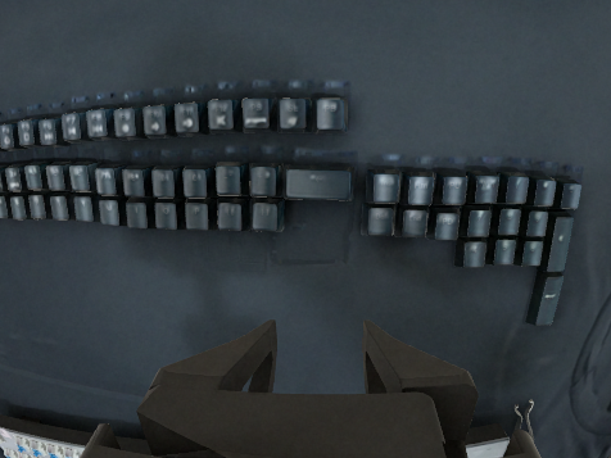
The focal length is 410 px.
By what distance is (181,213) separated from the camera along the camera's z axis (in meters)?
0.219

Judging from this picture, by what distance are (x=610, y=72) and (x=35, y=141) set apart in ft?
1.125

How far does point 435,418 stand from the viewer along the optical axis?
0.271ft

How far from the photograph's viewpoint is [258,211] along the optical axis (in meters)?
0.212

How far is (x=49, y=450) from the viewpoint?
0.256m

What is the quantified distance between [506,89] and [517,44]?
2.7 cm

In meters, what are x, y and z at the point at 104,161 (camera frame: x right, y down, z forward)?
(-0.117, -0.038, 0.218)

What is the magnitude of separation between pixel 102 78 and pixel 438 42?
184 millimetres

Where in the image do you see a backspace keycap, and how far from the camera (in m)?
[335,181], 0.203 m

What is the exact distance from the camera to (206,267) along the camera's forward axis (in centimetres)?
23.4

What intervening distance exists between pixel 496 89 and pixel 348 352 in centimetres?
17.5

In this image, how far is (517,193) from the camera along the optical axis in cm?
20.0

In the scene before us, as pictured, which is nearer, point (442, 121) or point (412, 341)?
point (442, 121)

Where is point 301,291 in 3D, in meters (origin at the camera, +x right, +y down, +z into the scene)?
(-0.003, 0.036, 0.235)

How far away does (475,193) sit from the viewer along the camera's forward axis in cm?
20.0

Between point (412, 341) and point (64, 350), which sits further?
point (64, 350)

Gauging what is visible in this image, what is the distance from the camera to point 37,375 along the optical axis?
274 mm

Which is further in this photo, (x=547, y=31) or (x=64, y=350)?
(x=64, y=350)

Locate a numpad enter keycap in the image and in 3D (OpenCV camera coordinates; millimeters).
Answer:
(551,289), at (147, 38, 217)
